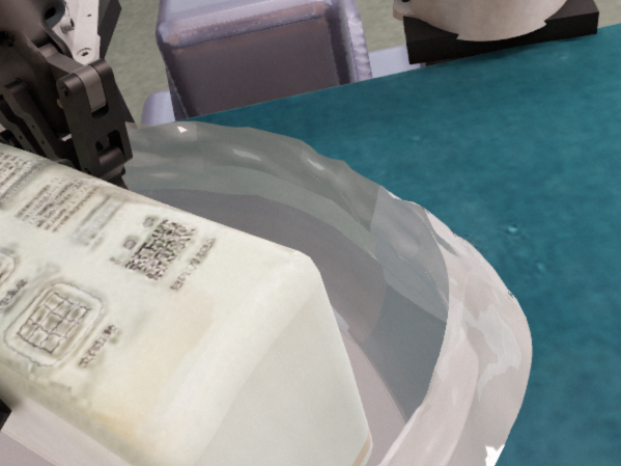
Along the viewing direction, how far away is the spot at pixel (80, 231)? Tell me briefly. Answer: It's about 31.2 cm away.
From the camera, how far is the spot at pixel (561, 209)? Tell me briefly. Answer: Around 51.9 cm.
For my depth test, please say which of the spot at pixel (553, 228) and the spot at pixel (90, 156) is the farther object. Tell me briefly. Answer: The spot at pixel (553, 228) is deeper.
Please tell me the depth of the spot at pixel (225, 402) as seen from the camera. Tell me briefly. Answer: About 25.3 cm from the camera.
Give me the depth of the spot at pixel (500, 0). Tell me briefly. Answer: That's 61.5 cm.
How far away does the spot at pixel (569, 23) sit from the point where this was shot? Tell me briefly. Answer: It's 63.6 cm away.
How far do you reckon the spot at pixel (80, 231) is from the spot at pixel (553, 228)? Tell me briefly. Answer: Around 33.8 cm.
